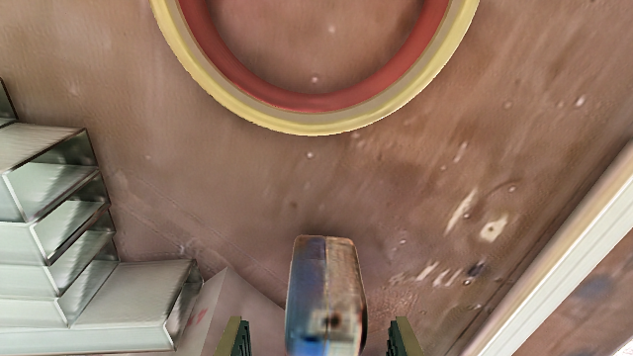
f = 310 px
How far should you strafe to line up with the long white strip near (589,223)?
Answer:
My estimate is 0.122 m right.
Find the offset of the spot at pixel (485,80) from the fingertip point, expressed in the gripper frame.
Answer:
Head 0.064 m right, 0.094 m up and 0.030 m forward.
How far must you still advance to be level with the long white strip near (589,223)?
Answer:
It's 0.029 m.
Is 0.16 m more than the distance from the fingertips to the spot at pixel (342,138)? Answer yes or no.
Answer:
Yes.
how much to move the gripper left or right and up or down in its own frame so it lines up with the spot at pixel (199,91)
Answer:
In the tool frame, pointing the fingers straight at the spot at pixel (199,91) calls for a shift of 0.047 m left and 0.090 m up.
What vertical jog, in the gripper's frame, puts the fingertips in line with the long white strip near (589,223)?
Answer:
The gripper's vertical error to the long white strip near (589,223), expressed in its own frame, is 0.033 m up.
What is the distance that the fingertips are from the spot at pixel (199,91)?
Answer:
Close to 0.107 m.
